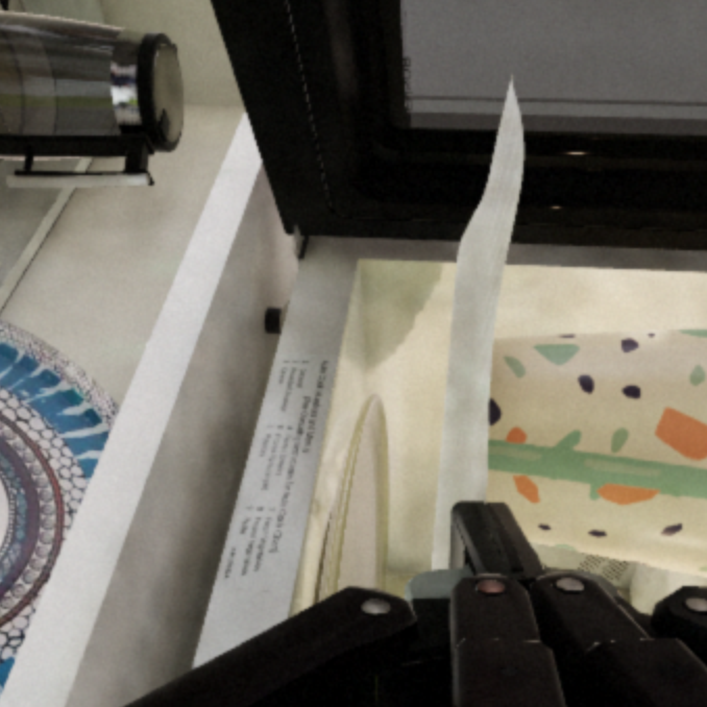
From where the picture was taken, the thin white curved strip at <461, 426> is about 19.7cm away.
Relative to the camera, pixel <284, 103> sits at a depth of 35.2cm.
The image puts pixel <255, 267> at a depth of 41.7cm.
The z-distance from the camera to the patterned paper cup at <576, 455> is 23.2cm.
